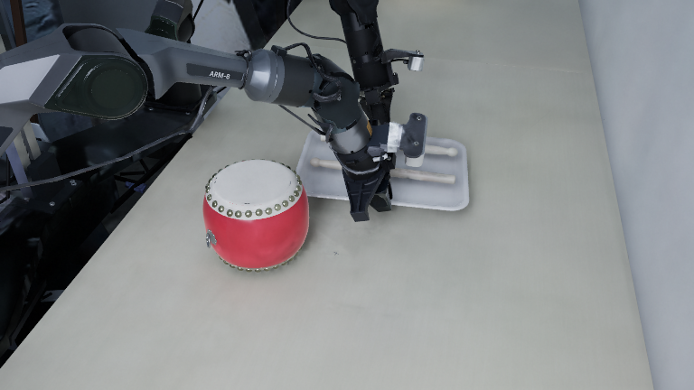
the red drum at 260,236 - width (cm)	13
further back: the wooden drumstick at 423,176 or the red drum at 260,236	wooden drumstick
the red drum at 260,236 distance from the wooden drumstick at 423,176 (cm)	30
